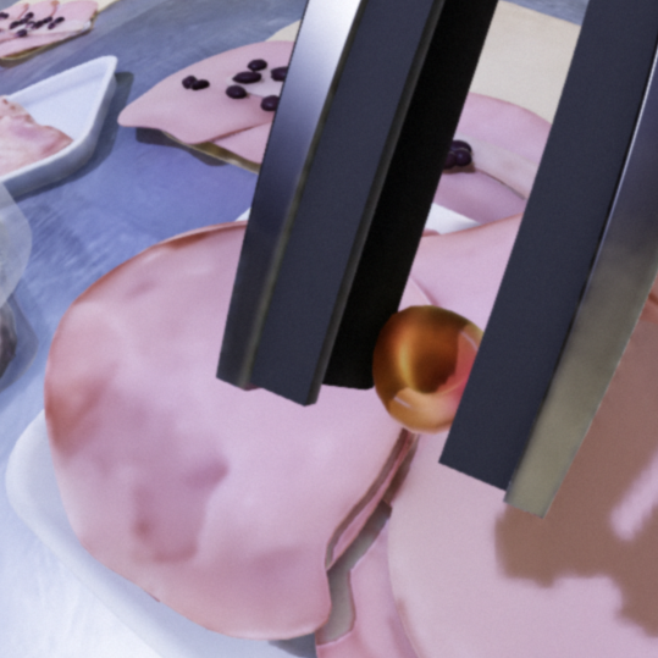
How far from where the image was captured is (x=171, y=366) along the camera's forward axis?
16.7 cm

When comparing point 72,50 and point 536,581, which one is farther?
point 72,50

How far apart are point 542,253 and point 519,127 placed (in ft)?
0.78

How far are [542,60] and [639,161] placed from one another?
0.31 m

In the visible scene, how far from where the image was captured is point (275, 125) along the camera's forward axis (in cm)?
6.6

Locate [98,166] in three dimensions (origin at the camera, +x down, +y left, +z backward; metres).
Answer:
(-0.093, 0.128, -0.313)

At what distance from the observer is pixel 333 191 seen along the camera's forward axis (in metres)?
0.06

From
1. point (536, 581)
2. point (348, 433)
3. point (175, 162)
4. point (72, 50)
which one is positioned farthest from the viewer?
point (72, 50)

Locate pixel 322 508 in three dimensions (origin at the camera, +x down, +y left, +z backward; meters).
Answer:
(0.043, 0.002, -0.140)

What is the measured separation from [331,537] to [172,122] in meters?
0.24

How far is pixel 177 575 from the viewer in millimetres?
129

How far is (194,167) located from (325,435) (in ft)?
0.62

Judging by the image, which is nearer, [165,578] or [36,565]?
[165,578]

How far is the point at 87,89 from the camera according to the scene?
1.223ft

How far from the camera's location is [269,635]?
0.12 meters

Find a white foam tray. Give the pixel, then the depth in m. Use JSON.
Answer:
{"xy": [84, 116], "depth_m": 0.347}

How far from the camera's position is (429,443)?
0.15 m

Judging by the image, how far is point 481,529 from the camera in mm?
137
